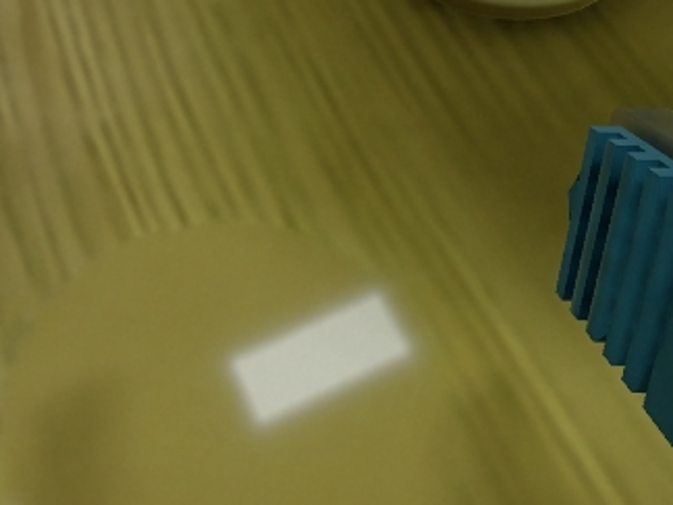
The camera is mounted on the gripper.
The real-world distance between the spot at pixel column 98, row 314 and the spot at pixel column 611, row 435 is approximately 110 millimetres.
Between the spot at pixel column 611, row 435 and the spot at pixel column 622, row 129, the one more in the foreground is the spot at pixel column 622, row 129.
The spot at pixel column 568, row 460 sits 157 millimetres from the camera.
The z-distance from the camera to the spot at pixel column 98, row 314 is 161 millimetres.
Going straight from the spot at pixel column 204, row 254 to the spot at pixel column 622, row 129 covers 106 millimetres.
